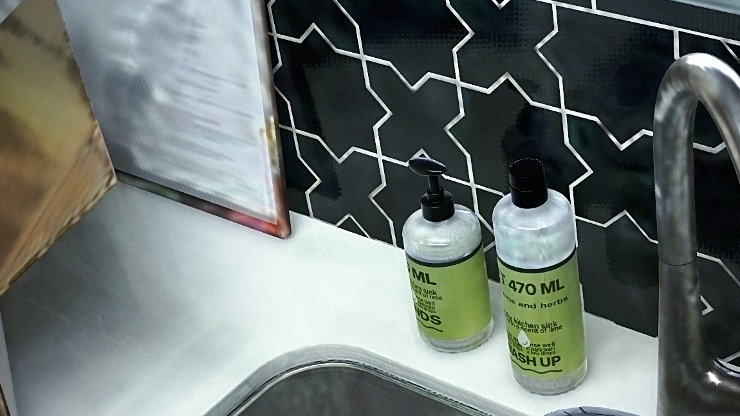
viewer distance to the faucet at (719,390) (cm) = 120
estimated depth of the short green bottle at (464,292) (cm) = 135
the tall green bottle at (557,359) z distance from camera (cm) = 130
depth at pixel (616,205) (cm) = 131
